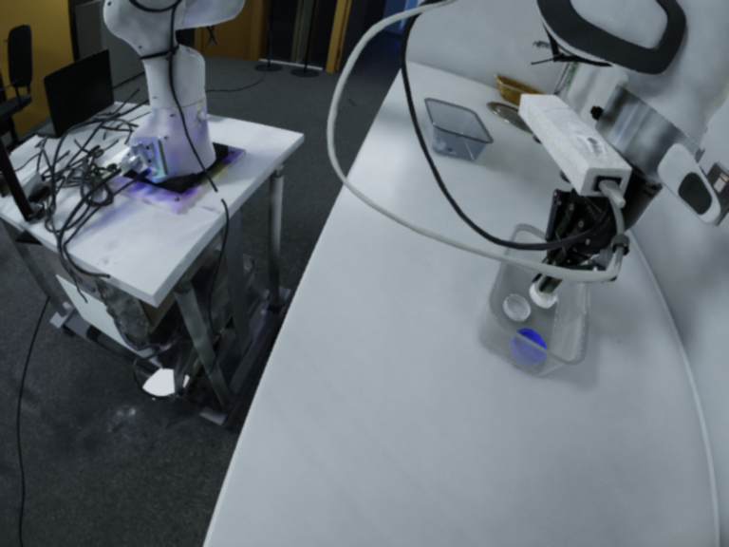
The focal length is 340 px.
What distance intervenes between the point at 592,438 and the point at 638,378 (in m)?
0.134

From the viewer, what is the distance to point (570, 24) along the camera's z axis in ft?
0.502

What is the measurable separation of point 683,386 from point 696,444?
9.1 cm

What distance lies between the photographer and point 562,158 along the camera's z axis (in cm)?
19.0

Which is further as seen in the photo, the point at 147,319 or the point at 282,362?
the point at 147,319

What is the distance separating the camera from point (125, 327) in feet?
1.913

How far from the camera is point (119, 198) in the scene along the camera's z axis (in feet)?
1.806

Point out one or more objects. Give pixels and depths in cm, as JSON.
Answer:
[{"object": "whitish cap", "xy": [514, 305], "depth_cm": 34.8}, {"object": "laptop", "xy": [84, 84], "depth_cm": 67.8}, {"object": "clear plastic container", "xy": [446, 136], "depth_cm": 52.5}]

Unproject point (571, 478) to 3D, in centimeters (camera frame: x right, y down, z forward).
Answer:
(18.7, 18.4, 22.6)

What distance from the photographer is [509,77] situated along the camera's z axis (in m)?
1.032

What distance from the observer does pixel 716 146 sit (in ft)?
1.051

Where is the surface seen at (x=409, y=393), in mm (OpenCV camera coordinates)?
(37, 98, 265)

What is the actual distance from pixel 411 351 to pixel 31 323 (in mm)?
1700

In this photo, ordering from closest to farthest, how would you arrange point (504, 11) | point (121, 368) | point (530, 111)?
point (530, 111) → point (504, 11) → point (121, 368)

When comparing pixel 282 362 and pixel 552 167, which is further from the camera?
pixel 552 167

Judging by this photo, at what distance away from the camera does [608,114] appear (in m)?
0.199

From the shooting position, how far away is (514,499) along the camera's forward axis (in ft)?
0.693

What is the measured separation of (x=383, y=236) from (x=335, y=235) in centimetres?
5.6
